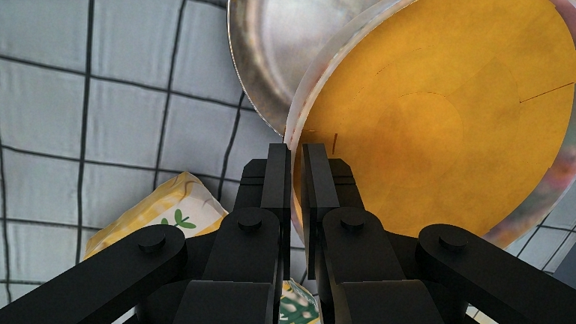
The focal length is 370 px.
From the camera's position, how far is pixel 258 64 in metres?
0.191

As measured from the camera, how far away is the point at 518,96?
0.128m

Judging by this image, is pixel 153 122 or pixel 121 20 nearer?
pixel 121 20

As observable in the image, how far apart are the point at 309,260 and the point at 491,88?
90 mm

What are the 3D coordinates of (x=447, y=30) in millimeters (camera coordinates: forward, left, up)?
(114, -49, 41)

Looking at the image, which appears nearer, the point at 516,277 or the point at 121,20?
the point at 516,277

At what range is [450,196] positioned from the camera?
146mm

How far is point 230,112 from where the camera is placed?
0.204m

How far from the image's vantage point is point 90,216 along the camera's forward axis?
0.708 feet

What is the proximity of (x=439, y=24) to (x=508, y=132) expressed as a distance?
0.053 metres

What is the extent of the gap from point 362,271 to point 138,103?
0.164m

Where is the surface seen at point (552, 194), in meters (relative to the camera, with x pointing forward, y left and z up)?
(0.146, -0.105, -0.013)

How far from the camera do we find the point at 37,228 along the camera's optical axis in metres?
0.214

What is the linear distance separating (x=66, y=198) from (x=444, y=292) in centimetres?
20.7

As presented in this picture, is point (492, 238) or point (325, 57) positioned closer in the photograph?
point (325, 57)

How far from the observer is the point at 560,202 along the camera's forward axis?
297 mm

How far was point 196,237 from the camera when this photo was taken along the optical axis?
79 mm
